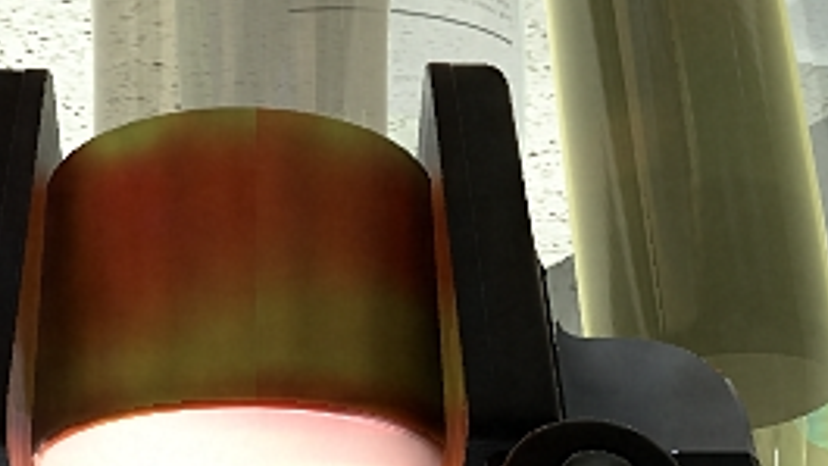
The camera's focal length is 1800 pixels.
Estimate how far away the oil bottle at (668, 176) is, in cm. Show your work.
Real size ≈ 6.2 cm
Opposite edges: (566, 194), (811, 153)
Apparent size = √((811 − 566)² + (194 − 153)²) = 248 px
Distance = focal length × real size / apparent size = 1800 × 6.2 / 248 = 45.0 cm
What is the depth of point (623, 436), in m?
0.109
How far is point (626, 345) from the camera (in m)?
0.122
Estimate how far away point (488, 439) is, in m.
0.115
